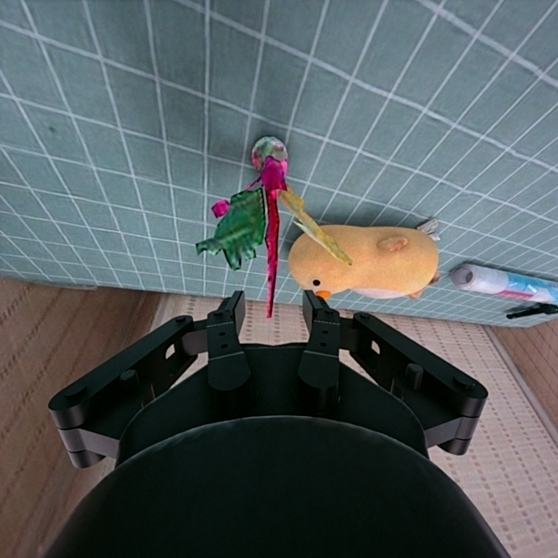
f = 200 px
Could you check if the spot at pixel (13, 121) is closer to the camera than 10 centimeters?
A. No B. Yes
A.
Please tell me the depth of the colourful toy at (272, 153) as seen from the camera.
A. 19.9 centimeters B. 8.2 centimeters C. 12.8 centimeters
A.
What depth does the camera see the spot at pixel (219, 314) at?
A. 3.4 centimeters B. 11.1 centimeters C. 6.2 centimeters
B.
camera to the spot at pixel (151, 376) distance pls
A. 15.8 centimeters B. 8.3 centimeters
B.
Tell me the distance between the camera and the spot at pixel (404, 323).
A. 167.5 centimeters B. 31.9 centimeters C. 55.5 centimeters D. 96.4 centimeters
C.
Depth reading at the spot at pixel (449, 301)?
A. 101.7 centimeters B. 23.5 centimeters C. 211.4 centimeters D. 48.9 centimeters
D.
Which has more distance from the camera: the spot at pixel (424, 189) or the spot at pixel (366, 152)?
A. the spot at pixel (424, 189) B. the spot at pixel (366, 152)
A.
